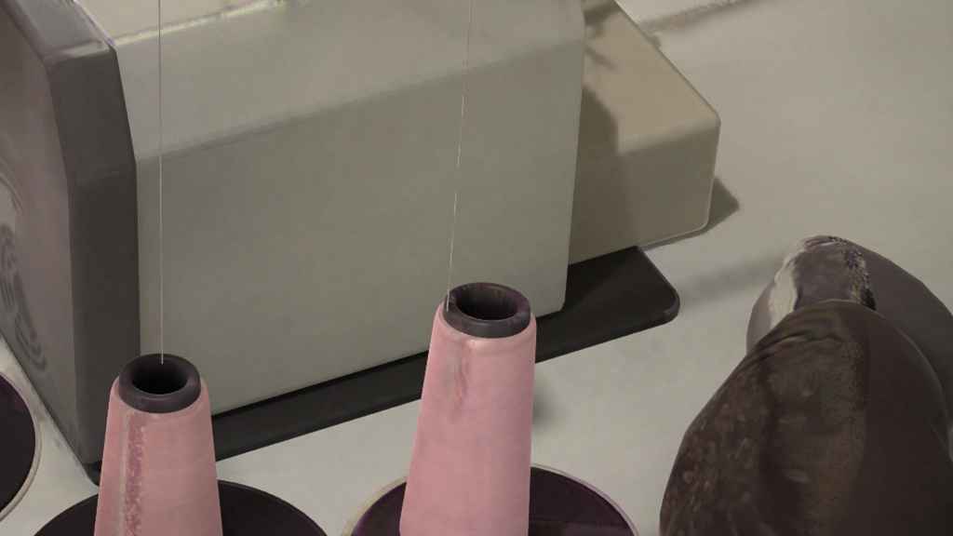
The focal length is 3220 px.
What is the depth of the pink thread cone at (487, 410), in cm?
119.7
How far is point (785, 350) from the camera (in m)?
1.35
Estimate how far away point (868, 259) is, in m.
1.43
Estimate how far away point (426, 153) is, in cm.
141.5
